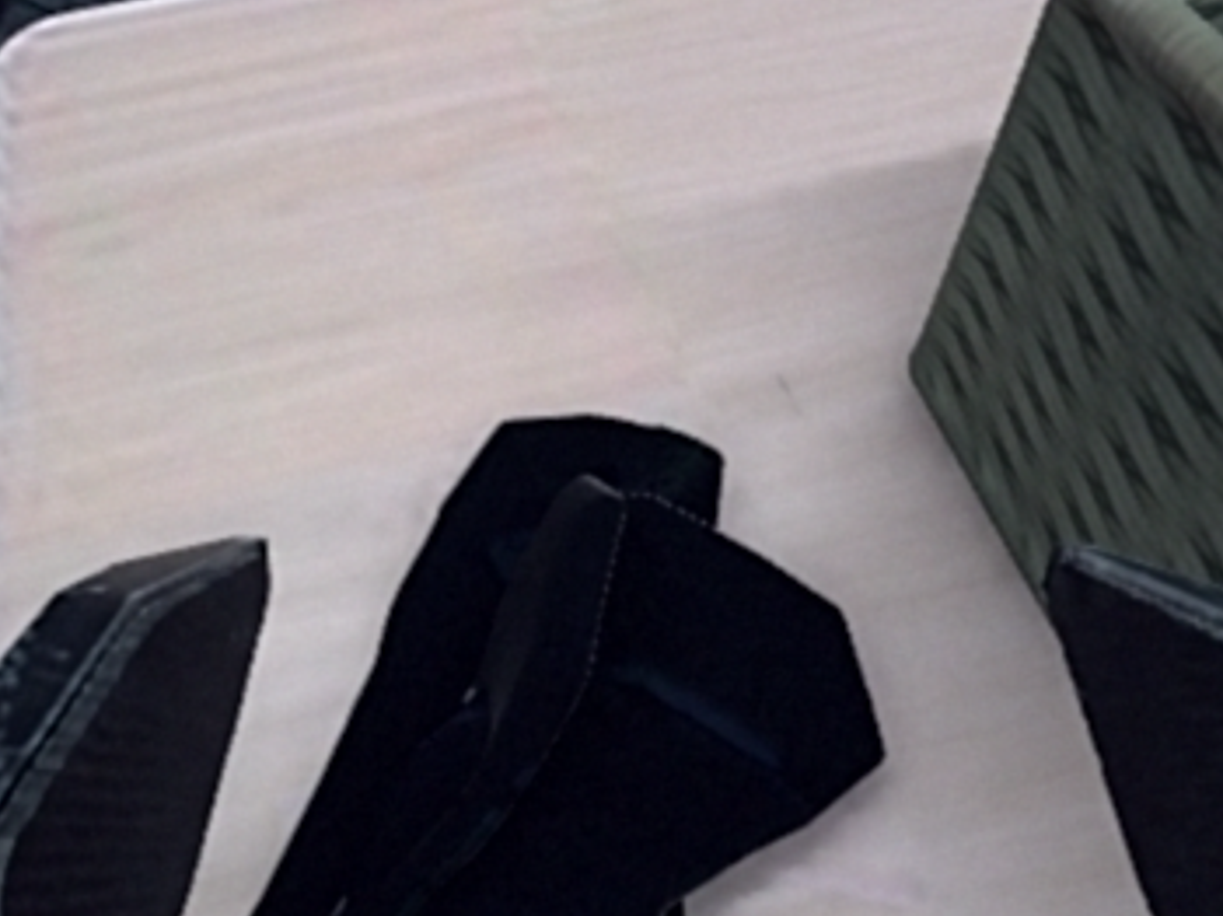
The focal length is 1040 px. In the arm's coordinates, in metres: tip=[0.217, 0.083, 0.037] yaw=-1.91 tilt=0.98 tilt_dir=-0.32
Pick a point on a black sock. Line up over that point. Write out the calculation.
Black sock: pixel (504, 861)
Where the gripper would land: (606, 783)
Offset right in the image ~ -0.017 m
Offset up in the image ~ -0.014 m
Image right, in the arm's axes = (cos(yaw), sin(yaw)) = (cos(-1.91), sin(-1.91)) = (-0.333, -0.943)
Image up, in the arm's axes = (-sin(yaw), cos(yaw)) = (0.943, -0.333)
Move = offset right * image right + offset up * image up = -0.017 * (-0.333, -0.943) + (-0.014) * (0.943, -0.333) = (-0.008, 0.021) m
Target = tip + move = (0.217, 0.083) + (-0.008, 0.021) = (0.209, 0.104) m
Distance to move = sqrt((-0.008)**2 + 0.021**2) = 0.022 m
Lined up before moving (within 0.02 m)? 0.022 >= 0.02, so no
